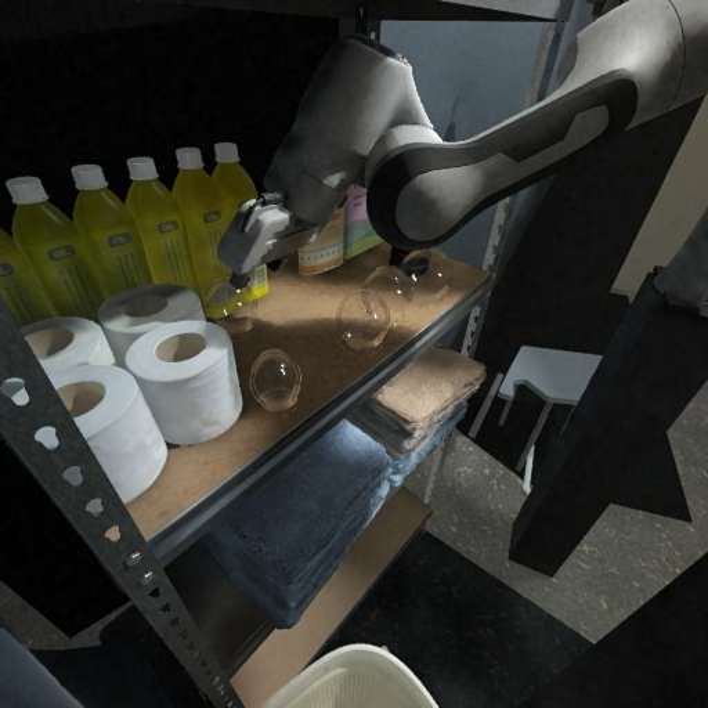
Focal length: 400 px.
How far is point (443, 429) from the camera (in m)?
0.870
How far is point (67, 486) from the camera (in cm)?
26.4
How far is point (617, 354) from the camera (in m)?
0.858
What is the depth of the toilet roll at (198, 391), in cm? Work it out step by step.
Real size ~ 13.6 cm
Endpoints: (163, 325), (221, 434)
Apparent size = sqrt((221 - 163)**2 + (434 - 325)**2) = 123 px
Depth = focal length * real size / apparent size = 400 * 13.6 / 123 = 44.2 cm
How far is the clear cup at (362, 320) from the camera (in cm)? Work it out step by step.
Real size ~ 9.4 cm
Endpoints: (362, 287), (362, 355)
Apparent size = 355 - 287 = 68 px
Depth = focal length * real size / apparent size = 400 * 9.4 / 68 = 55.3 cm
